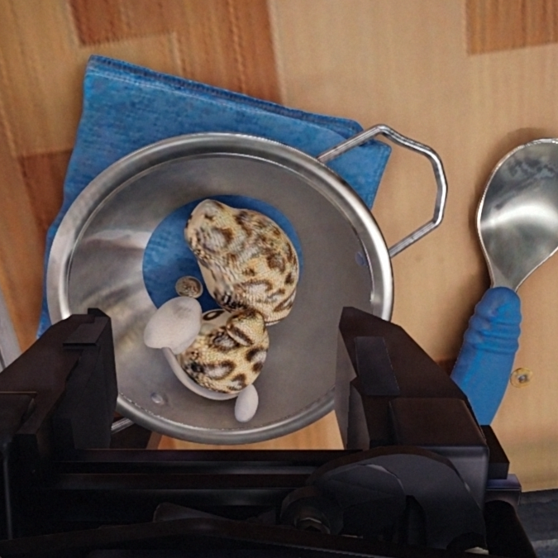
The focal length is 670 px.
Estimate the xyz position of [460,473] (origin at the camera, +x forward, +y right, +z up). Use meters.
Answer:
(0.098, 0.026, -0.028)

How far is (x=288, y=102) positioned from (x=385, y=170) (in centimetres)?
3.9

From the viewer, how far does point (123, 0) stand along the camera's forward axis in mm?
196

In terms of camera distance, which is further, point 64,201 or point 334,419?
point 334,419

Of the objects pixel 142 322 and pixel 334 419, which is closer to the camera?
pixel 142 322

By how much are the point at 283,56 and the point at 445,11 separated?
50 mm

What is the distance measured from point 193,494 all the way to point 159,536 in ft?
0.065

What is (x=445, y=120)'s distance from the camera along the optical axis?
0.693ft

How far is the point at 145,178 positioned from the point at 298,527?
0.127 meters

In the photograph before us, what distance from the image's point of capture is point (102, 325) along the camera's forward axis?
0.138 meters

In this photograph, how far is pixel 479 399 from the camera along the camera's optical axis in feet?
0.758

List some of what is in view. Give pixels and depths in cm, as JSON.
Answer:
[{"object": "spoon", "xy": [538, 217], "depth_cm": 22.2}]

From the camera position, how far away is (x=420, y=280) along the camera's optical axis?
0.764ft

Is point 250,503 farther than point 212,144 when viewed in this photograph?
No

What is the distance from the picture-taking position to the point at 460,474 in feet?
0.312

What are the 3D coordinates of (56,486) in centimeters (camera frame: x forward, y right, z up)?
(10.3, -3.4, -3.2)

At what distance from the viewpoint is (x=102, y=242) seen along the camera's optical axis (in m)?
0.203

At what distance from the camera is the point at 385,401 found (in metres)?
0.112
